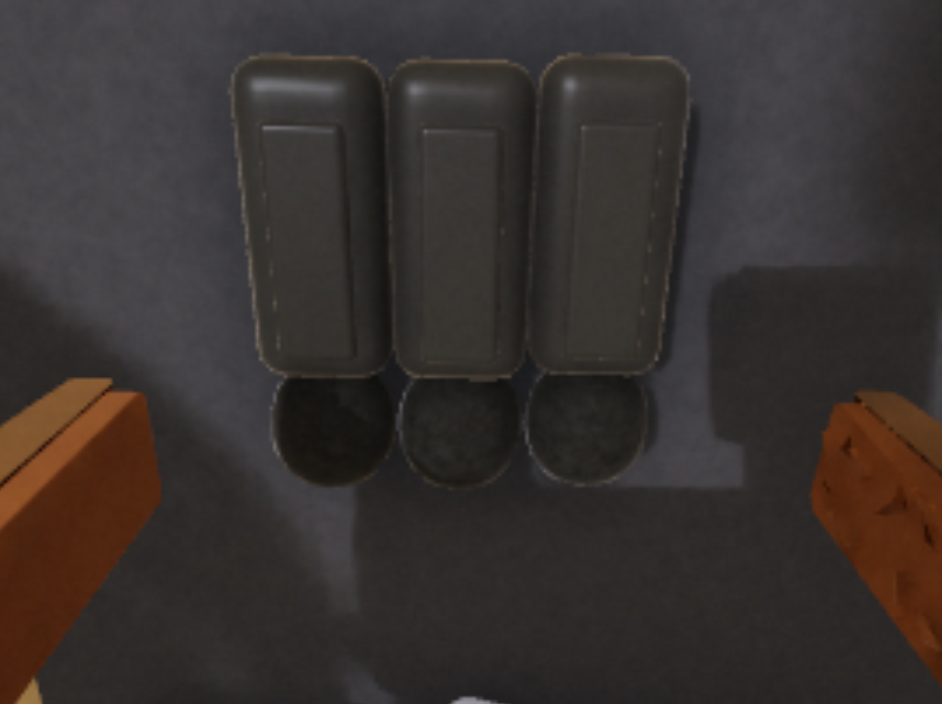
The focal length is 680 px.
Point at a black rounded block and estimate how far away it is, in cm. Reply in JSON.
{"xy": [334, 292], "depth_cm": 8.4}
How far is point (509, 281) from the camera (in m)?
0.09
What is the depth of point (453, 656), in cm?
12.5
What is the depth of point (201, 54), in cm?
8.8
